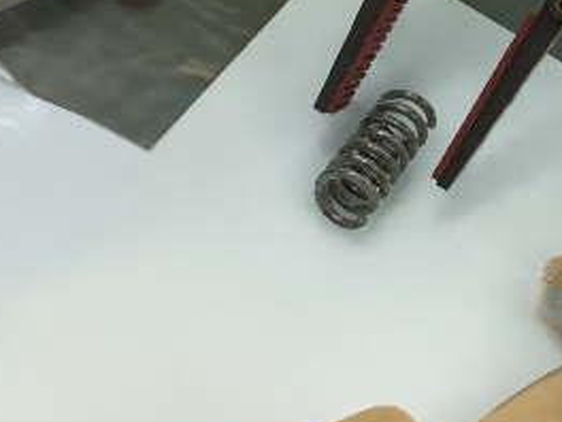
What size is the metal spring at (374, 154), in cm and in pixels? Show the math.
Physical size ≈ 6.0 cm
Edge pixels: (327, 219), (418, 95)
Size in pixels = sqrt((418 - 327)^2 + (219 - 95)^2) = 154 px
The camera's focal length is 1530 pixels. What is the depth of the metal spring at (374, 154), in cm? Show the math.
Distance = focal length * physical size / size in pixels = 1530 * 6.0 / 154 = 59.6 cm
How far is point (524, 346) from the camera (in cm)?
55.2
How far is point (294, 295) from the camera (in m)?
0.54
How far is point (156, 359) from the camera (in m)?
0.50
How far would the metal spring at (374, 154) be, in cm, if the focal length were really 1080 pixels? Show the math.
Distance = focal length * physical size / size in pixels = 1080 * 6.0 / 154 = 42.1 cm
